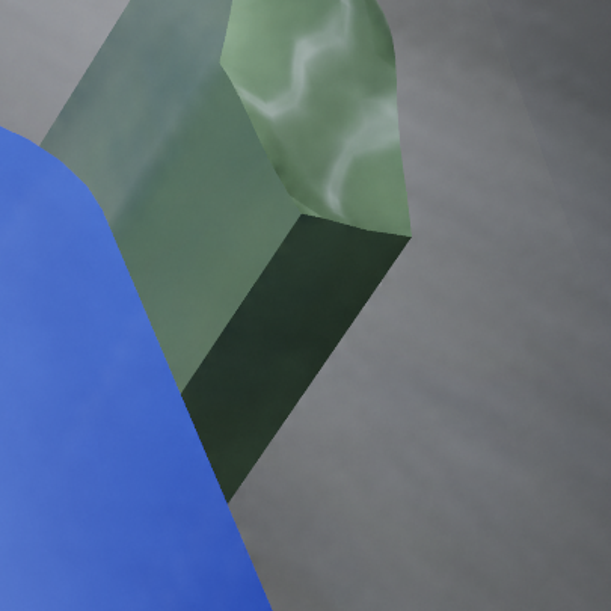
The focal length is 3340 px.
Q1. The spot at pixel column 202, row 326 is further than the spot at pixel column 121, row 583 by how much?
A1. 0.62 metres

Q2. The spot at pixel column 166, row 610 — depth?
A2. 0.83 metres

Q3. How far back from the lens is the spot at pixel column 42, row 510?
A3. 0.84 metres

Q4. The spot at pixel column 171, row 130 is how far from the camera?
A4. 1.52 metres

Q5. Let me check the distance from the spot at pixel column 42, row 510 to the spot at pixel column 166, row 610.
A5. 0.04 metres

